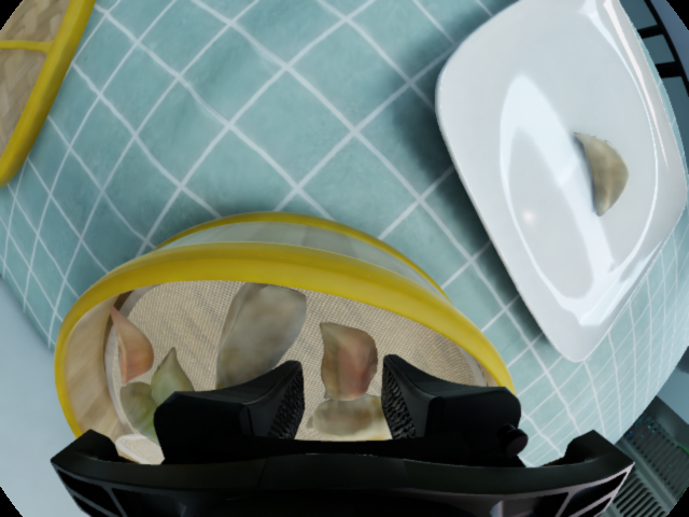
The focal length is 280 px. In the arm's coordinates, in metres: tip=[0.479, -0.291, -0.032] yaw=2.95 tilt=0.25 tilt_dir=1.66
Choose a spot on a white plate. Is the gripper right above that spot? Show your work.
White plate: at (505, 163)
Where the gripper would land: (342, 364)
Error right in the picture ≈ 0.090 m
Error up in the picture ≈ 0.098 m
Picture right, in the arm's axes = (cos(yaw), sin(yaw)) = (cos(2.95), sin(2.95)) = (-0.982, 0.190)
Picture up, in the arm's axes = (-sin(yaw), cos(yaw)) = (-0.190, -0.982)
Move = error right * picture right + error up * picture up = 0.090 * (-0.982, 0.190) + 0.098 * (-0.190, -0.982) = (-0.107, -0.079) m
Target = tip + move = (0.479, -0.291) + (-0.107, -0.079) = (0.372, -0.370) m
Distance to move = sqrt((-0.107)^2 + (-0.079)^2) = 0.133 m
Lined up (within 0.02 m)? 0.133 >= 0.02, so no
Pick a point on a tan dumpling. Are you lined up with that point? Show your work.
Tan dumpling: at (613, 179)
Where the gripper would land: (342, 364)
Error right in the picture ≈ 0.173 m
Error up in the picture ≈ 0.100 m
Picture right, in the arm's axes = (cos(yaw), sin(yaw)) = (cos(2.95), sin(2.95)) = (-0.982, 0.190)
Picture up, in the arm's axes = (-sin(yaw), cos(yaw)) = (-0.190, -0.982)
Move = error right * picture right + error up * picture up = 0.173 * (-0.982, 0.190) + 0.100 * (-0.190, -0.982) = (-0.189, -0.065) m
Target = tip + move = (0.479, -0.291) + (-0.189, -0.065) = (0.290, -0.356) m
Distance to move = sqrt((-0.189)^2 + (-0.065)^2) = 0.200 m
Lined up (within 0.02 m)? 0.200 >= 0.02, so no
